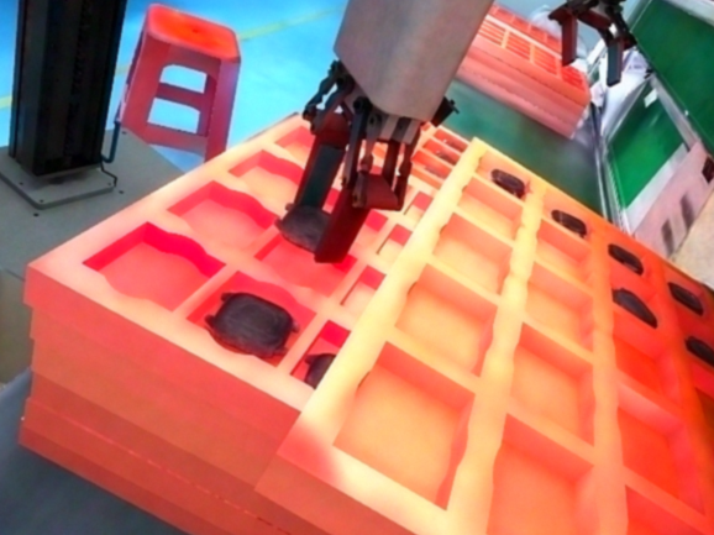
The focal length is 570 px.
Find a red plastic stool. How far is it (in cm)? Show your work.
Location: (141, 85)
Opposite edges: (166, 146), (205, 19)
Size in pixels = sqrt((205 - 166)^2 + (146 - 19)^2) = 133 px
Actual size ≈ 46.3 cm
Distance = focal length * actual size / size in pixels = 570 * 46.3 / 133 = 198.4 cm
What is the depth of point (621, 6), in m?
0.817
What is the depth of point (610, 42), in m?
0.837
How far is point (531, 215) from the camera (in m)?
0.559
